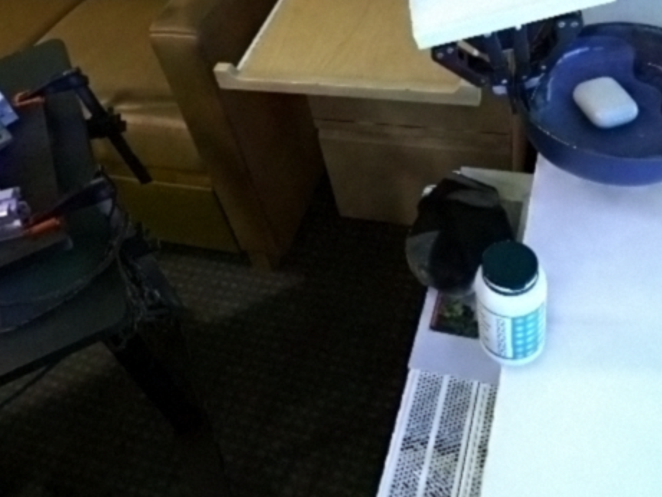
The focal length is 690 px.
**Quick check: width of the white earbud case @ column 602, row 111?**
4.4 centimetres.

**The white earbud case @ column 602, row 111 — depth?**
63.6 centimetres.

